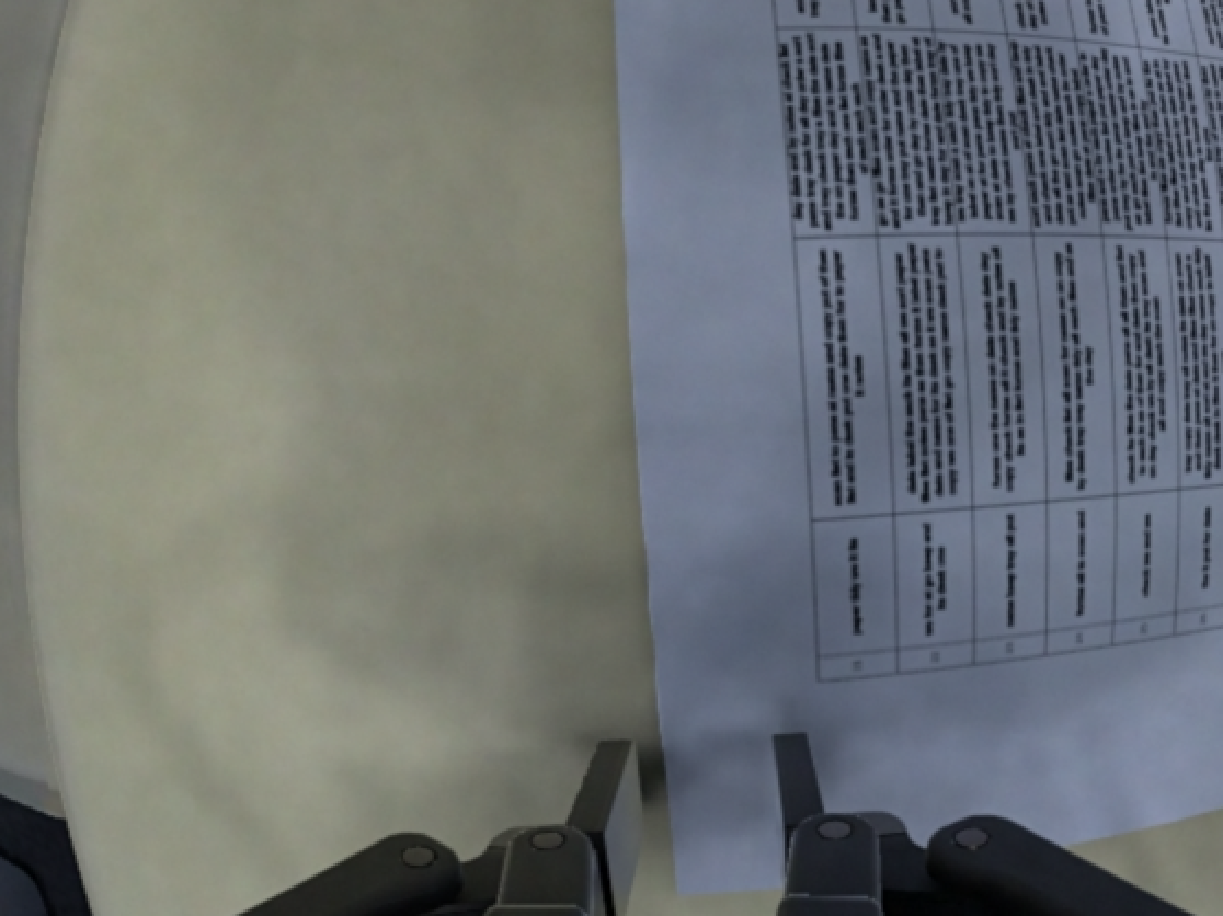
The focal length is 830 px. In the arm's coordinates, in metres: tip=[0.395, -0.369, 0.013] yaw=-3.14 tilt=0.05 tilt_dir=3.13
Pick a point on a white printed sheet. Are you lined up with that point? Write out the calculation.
White printed sheet: pixel (1031, 60)
Going straight down, the gripper lands at: (706, 767)
Gap right in the picture ≈ 0.073 m
Gap up in the picture ≈ 0.141 m
Picture right, in the arm's axes = (cos(yaw), sin(yaw)) = (cos(-3.14), sin(-3.14)) = (-1.000, -0.002)
Picture up, in the arm's axes = (-sin(yaw), cos(yaw)) = (0.002, -1.000)
Move = gap right × picture right + gap up × picture up = 0.073 × (-1.000, -0.002) + 0.141 × (0.002, -1.000) = (-0.073, -0.141) m
Goal = tip + move = (0.395, -0.369) + (-0.073, -0.141) = (0.322, -0.510) m
Length of the move = √((-0.073)² + (-0.141)²) = 0.159 m
Lined up (within 0.02 m)? 0.159 ≥ 0.02, so no
